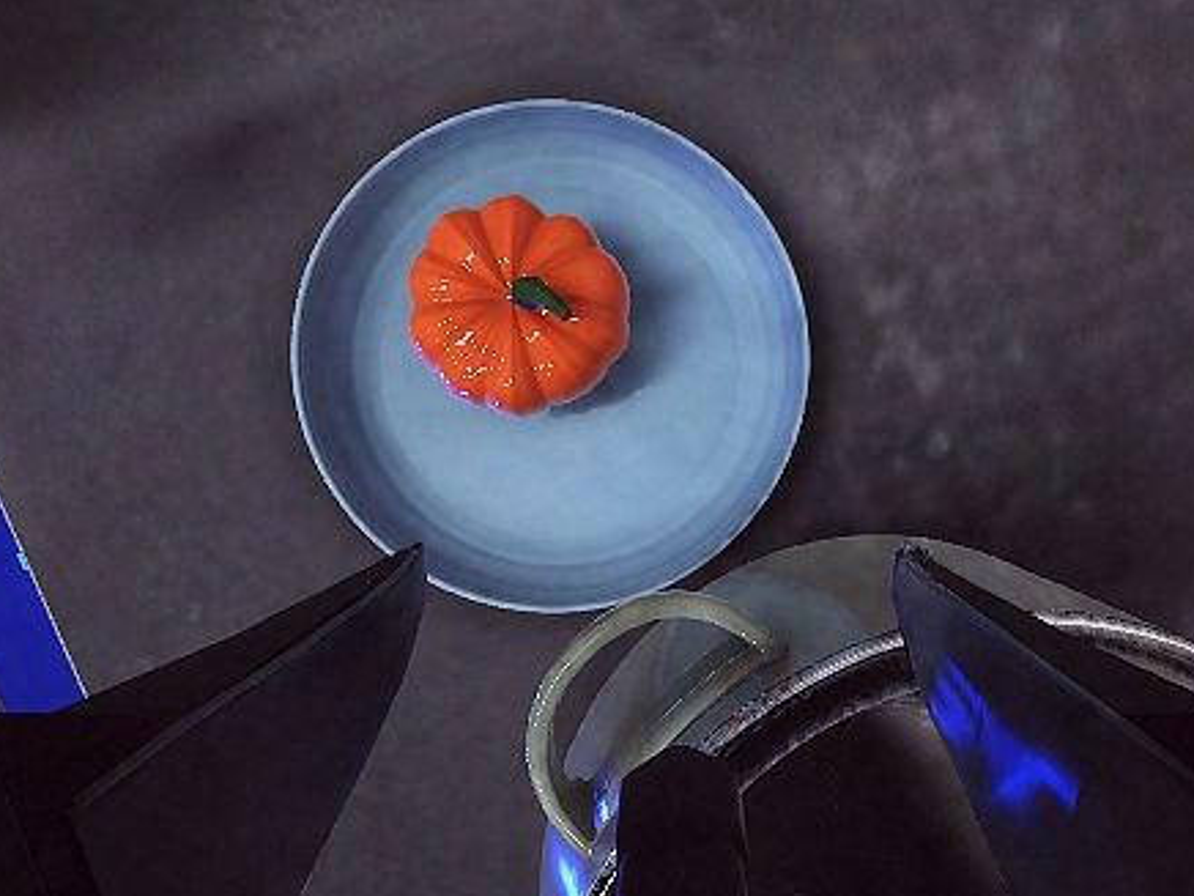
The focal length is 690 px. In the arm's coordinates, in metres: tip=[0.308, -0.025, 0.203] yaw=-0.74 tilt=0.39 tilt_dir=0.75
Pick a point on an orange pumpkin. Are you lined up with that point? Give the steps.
Orange pumpkin: pixel (477, 324)
Spot straight below the gripper: (639, 505)
Gap right in the picture ≈ -0.057 m
Gap up in the picture ≈ 0.063 m
Picture right, in the arm's axes = (cos(yaw), sin(yaw)) = (cos(-0.74), sin(-0.74)) = (0.738, -0.674)
Picture up, in the arm's axes = (-sin(yaw), cos(yaw)) = (0.674, 0.738)
Move = gap right * picture right + gap up * picture up = -0.057 * (0.738, -0.674) + 0.063 * (0.674, 0.738) = (0.000, 0.085) m
Goal = tip + move = (0.308, -0.025) + (0.000, 0.085) = (0.308, 0.060) m
Length of the move = sqrt(0.000^2 + 0.085^2) = 0.085 m
Lined up (within 0.02 m)? 0.085 >= 0.02, so no
